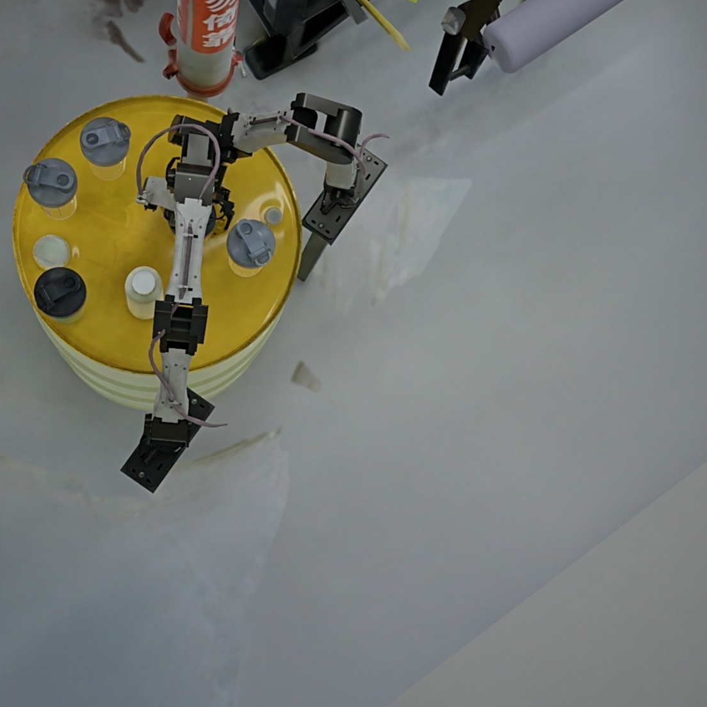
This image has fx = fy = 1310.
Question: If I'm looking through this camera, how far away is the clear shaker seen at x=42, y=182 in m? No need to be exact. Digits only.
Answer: 2.4

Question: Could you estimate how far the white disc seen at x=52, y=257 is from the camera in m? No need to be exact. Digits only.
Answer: 2.6

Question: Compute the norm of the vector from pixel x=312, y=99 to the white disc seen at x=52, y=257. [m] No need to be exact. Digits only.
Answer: 0.7

